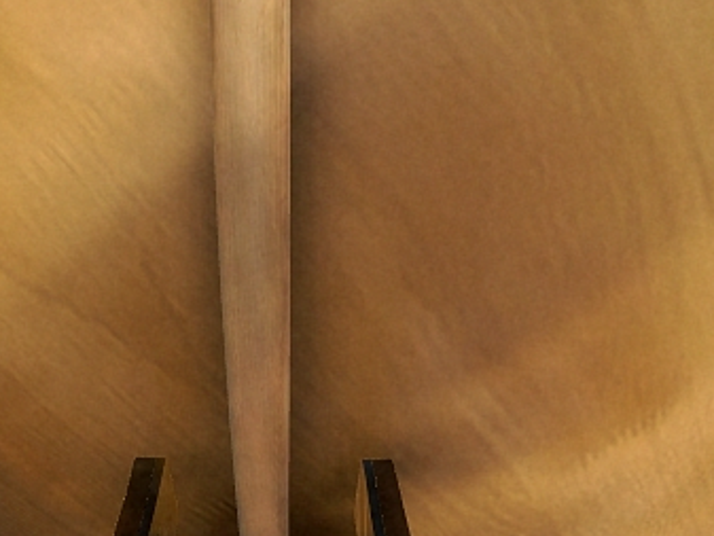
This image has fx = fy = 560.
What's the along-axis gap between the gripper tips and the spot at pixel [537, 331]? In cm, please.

0.6 centimeters

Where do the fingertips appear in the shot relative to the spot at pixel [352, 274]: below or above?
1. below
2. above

1

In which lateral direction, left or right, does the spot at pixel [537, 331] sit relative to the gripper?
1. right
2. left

1

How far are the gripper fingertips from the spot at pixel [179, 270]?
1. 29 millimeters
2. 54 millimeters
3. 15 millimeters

2

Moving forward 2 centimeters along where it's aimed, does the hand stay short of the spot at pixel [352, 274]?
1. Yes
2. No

2

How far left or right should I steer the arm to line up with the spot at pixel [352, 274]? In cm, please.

1.7 centimeters to the right

